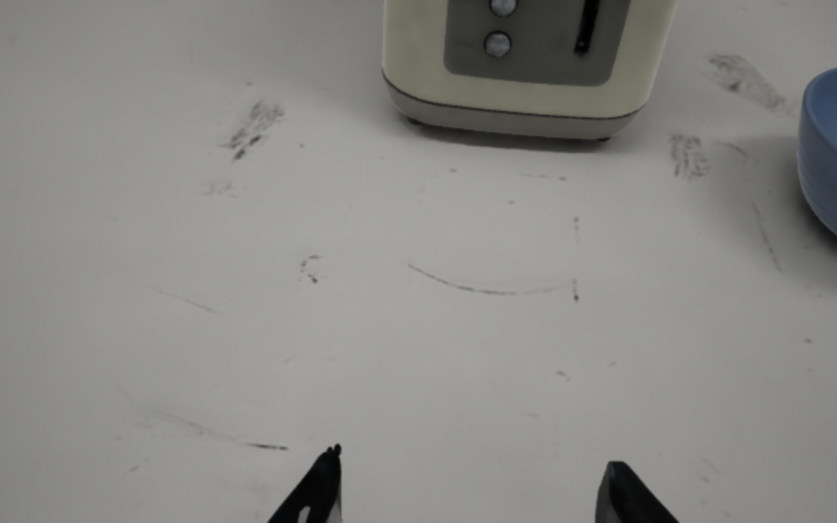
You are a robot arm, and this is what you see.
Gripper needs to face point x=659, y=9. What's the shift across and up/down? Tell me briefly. 4.2 in right and 1.7 in up, then it's aligned.
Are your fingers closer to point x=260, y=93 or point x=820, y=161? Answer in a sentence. It would be point x=820, y=161.
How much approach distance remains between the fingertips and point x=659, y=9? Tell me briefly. 10.0 in from the fingertips.
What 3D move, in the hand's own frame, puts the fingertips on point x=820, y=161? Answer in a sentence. Using the gripper's own axes, the move from the fingertips to point x=820, y=161 is 6.7 in right, 0.5 in down and 7.8 in forward.
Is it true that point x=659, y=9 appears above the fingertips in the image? Yes.
